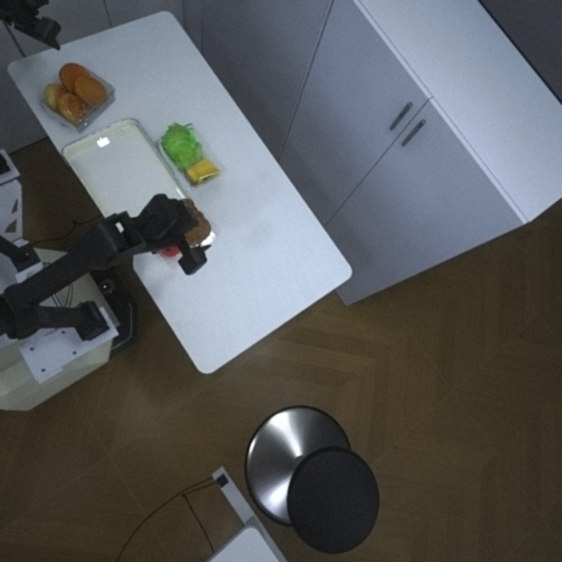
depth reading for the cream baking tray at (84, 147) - 3.8ft.
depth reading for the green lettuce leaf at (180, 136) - 3.8ft.
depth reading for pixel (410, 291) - 7.2ft.
